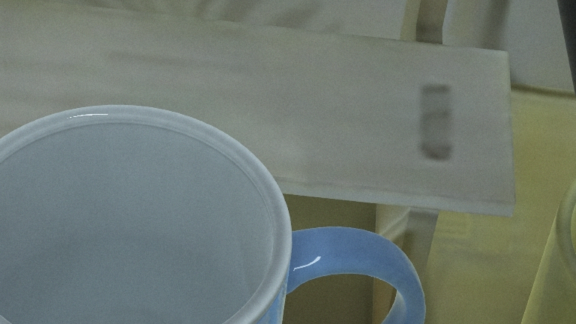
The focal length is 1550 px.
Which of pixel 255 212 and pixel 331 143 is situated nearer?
pixel 255 212

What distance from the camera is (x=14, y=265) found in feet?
1.315

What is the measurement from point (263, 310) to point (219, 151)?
5.1cm

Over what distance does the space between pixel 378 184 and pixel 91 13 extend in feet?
0.343

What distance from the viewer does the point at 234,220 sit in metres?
0.390

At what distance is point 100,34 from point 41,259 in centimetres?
8.1

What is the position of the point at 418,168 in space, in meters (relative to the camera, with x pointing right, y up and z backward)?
(0.036, -0.002, -0.432)

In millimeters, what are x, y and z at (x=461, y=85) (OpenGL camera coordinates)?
(51, 23, -456)

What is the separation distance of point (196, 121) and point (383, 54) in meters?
0.098

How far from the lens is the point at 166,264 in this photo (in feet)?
1.377

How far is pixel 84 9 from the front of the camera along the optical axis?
0.465m

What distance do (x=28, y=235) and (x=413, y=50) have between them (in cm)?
13.4

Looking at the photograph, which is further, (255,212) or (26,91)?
(26,91)

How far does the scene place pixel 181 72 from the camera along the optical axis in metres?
0.450

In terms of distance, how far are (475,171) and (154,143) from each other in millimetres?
97

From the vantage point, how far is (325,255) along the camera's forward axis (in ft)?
1.235

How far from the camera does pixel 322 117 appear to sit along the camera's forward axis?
442mm

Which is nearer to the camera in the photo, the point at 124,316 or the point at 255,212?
the point at 255,212

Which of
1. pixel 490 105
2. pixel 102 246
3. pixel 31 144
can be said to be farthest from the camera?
pixel 490 105

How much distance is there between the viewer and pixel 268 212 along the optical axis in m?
0.366

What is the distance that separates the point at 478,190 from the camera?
42.8 cm

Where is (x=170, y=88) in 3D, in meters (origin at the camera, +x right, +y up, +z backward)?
(-0.034, 0.021, -0.445)

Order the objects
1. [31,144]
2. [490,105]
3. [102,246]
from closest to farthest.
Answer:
[31,144] < [102,246] < [490,105]
